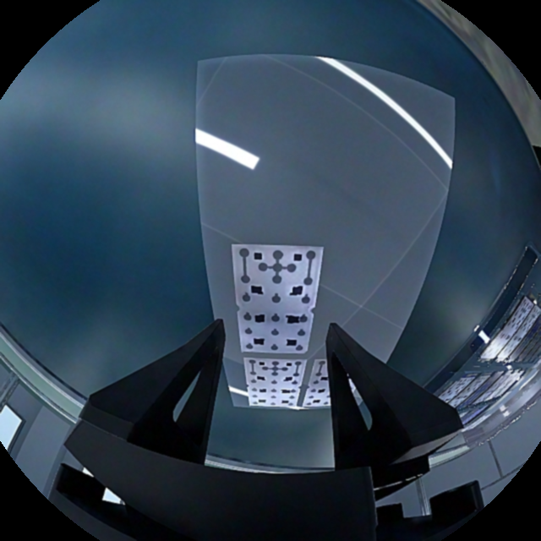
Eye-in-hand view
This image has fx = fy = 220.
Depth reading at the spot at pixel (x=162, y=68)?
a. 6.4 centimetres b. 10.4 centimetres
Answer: a
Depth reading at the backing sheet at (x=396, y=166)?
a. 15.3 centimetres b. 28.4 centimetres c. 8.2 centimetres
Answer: c
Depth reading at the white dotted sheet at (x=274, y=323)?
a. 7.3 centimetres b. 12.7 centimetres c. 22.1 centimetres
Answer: b
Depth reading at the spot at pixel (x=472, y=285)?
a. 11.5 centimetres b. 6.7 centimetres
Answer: a
